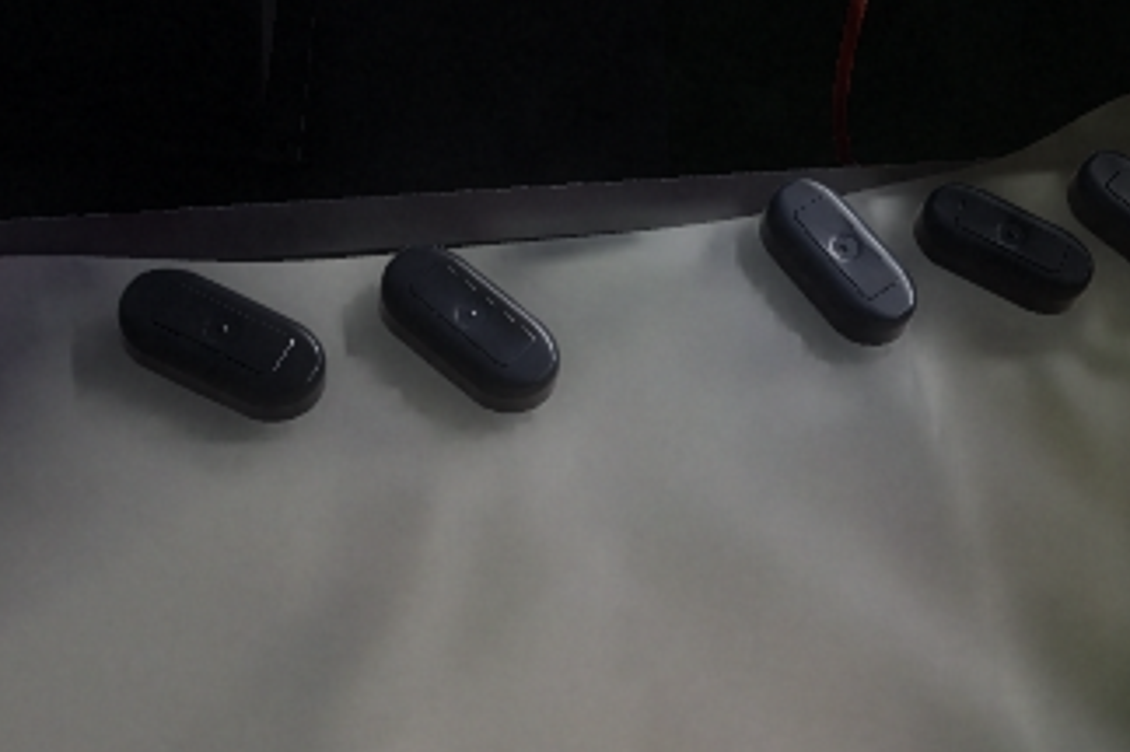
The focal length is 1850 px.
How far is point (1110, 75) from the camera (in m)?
1.355
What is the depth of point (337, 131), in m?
0.866
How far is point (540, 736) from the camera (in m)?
0.468
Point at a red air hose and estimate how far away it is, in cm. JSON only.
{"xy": [837, 124], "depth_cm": 108.9}
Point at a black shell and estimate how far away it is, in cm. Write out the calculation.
Position in the image: (809, 236)
Edge pixels: (776, 192), (902, 334)
Apparent size = sqrt((902 - 776)^2 + (334 - 192)^2) = 190 px
Physical size: about 5.7 cm
Depth = focal length * physical size / apparent size = 1850 * 5.7 / 190 = 55.5 cm
